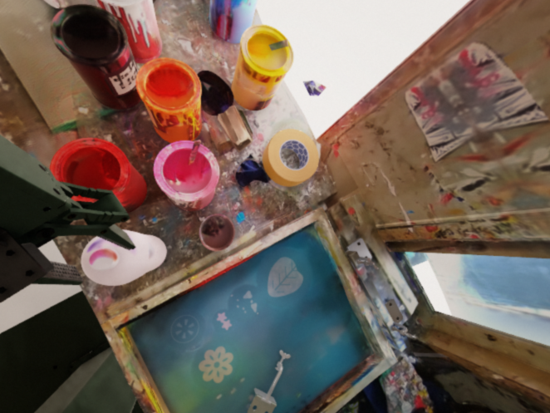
Q: Length of the straight line joining the yellow ink can at x=268, y=67 and pixel x=98, y=50?
A: 33.9 cm
Q: Is the pale block at x=243, y=139 more remote from the camera than the pink ink can at x=174, y=170?
A: yes
Q: the depth at pixel x=104, y=399?
A: 47.0 cm
Q: Please determine how far apart the pale block at x=243, y=139 and the pink ink can at x=174, y=170 are.
A: 20.6 cm
Q: Can you see whether pixel x=154, y=322 or pixel x=326, y=233 is farther from the camera?
A: pixel x=326, y=233
Q: From the camera's point of view, is the yellow ink can at x=268, y=67 more than 80 cm away?
A: no
